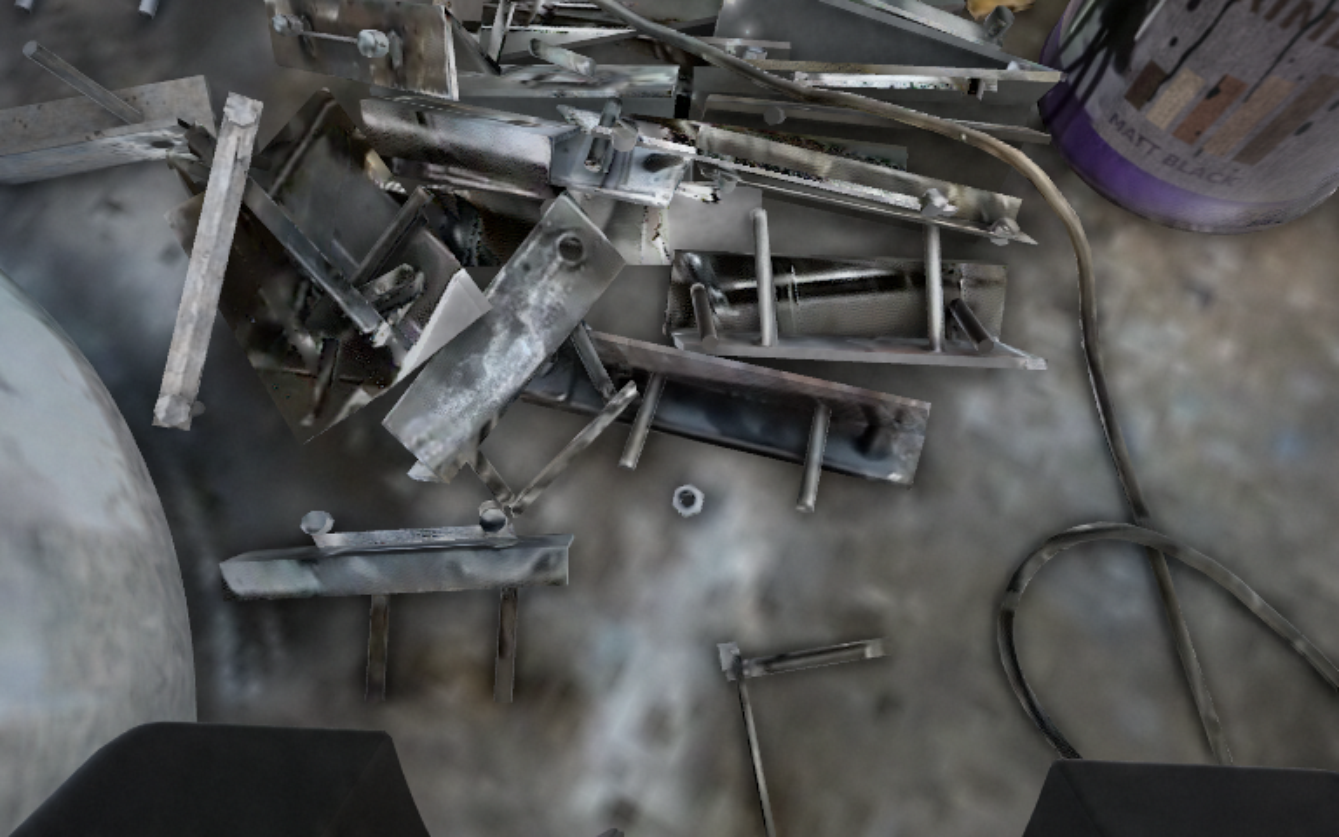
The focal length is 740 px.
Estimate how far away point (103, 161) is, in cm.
41.0
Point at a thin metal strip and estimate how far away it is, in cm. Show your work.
Position in the image: (218, 222)
Opposite edges: (175, 428), (251, 99)
Size in pixels = sqrt((251 - 175)^2 + (428 - 99)^2) = 338 px
Physical size: about 14.5 cm
Depth = focal length * physical size / size in pixels = 740 * 14.5 / 338 = 31.7 cm
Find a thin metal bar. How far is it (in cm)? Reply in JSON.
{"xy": [790, 663], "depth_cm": 32.4}
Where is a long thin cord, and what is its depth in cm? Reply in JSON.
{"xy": [1090, 351], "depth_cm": 36.2}
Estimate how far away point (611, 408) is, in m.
0.33
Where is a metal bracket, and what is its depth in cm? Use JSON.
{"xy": [337, 304], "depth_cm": 30.5}
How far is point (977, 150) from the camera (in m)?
0.38
